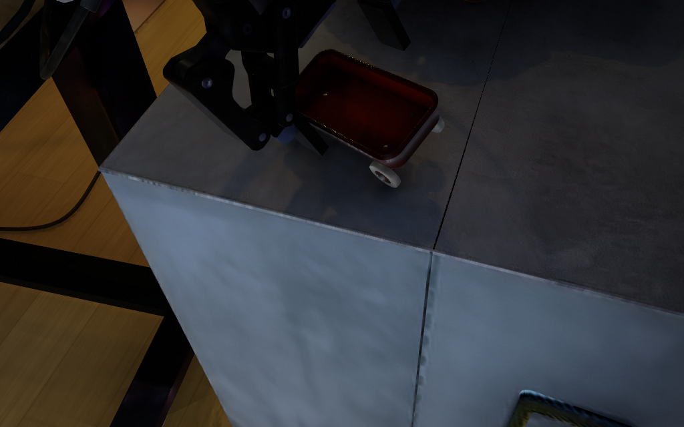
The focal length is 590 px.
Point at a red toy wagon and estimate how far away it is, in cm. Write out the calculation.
Location: (400, 107)
Opposite edges: (340, 141), (392, 74)
Size in the image = sqrt((392 - 340)**2 + (141 - 74)**2) = 85 px
Real size ~ 5.1 cm
Depth = focal length * real size / size in the image = 590 * 5.1 / 85 = 35.4 cm
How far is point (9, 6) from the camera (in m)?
0.49
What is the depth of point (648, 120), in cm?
38.9
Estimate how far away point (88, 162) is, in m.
1.49
